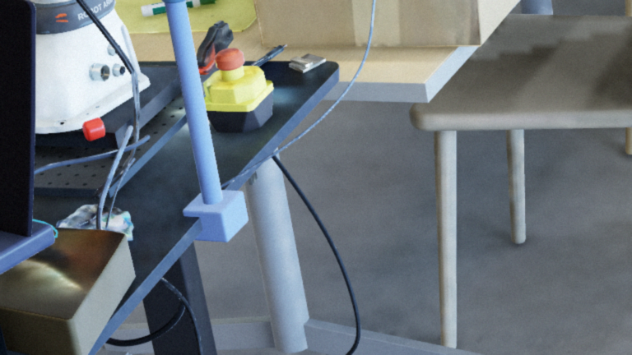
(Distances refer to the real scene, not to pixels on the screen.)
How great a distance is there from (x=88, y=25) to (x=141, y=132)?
15.7 centimetres

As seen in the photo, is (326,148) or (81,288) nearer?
(81,288)

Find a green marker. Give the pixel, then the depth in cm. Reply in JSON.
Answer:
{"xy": [147, 10], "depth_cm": 391.2}

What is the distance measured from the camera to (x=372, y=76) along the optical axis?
3.569m

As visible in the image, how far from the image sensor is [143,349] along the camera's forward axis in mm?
4340

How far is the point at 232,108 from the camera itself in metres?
3.284

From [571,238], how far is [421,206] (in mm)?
351

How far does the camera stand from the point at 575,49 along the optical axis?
426.8cm

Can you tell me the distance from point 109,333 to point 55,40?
1.816ft

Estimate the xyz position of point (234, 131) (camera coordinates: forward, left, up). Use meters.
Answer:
(3.303, 0.106, 0.059)

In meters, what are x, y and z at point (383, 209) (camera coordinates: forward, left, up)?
(4.876, -0.130, -0.061)

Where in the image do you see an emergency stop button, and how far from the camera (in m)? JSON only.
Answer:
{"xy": [237, 89], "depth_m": 3.274}

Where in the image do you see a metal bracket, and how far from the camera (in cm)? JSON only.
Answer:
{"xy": [300, 65], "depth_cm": 346.3}

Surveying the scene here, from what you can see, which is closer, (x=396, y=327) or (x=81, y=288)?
(x=81, y=288)

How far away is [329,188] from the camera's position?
16.410 ft

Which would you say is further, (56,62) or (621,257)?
(621,257)

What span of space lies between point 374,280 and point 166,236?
5.212ft

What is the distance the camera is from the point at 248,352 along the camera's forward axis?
14.569 ft

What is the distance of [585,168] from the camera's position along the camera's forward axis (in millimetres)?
4897

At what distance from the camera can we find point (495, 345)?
4318 mm

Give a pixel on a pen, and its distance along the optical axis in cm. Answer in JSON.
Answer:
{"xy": [277, 50], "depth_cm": 352.2}
